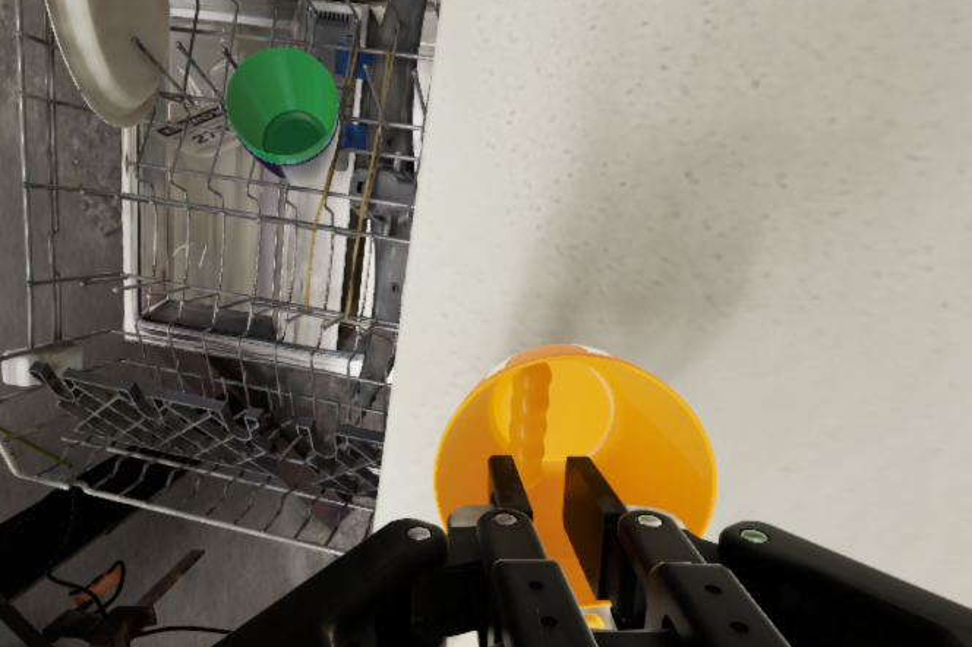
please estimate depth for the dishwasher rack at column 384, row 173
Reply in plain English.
In camera coordinates, the dishwasher rack at column 384, row 173 has a depth of 19.9 inches.

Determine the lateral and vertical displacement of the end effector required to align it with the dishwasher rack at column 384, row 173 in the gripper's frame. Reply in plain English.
Aligning the claw with the dishwasher rack at column 384, row 173 in the end effector's frame takes 2.8 inches left and 4.5 inches up.

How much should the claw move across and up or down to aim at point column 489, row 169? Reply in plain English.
The horizontal and vertical correction to target point column 489, row 169 is 0.3 inches left and 3.7 inches up.

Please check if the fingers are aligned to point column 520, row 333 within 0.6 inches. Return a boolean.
false

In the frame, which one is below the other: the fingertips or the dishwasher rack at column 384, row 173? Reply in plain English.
The fingertips appear below the dishwasher rack at column 384, row 173 in the frame.

